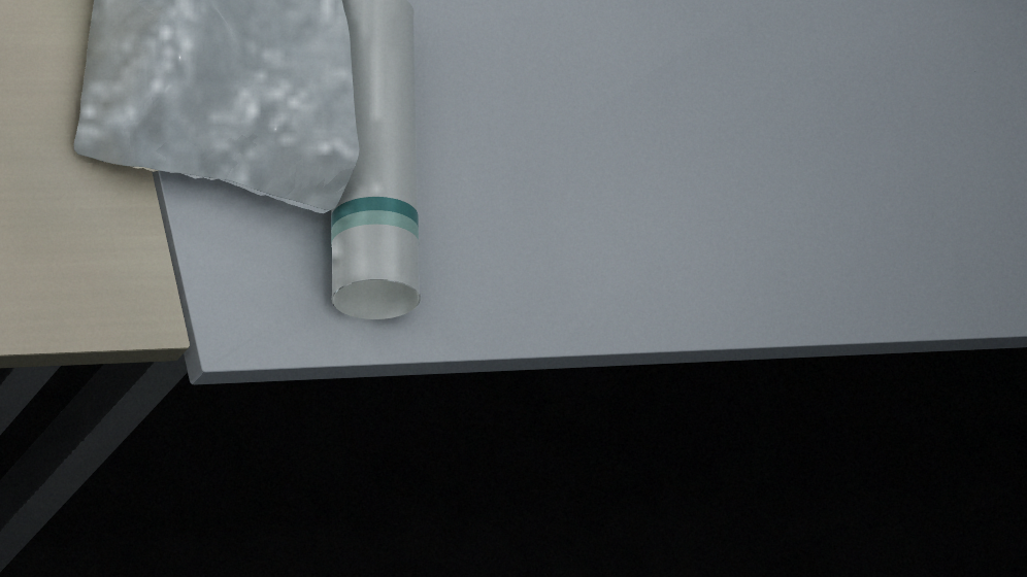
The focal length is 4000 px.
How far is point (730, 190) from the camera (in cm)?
331.3
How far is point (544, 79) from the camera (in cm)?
328.4
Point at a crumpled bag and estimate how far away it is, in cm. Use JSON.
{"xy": [181, 14], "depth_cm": 305.3}
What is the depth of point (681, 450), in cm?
410.2
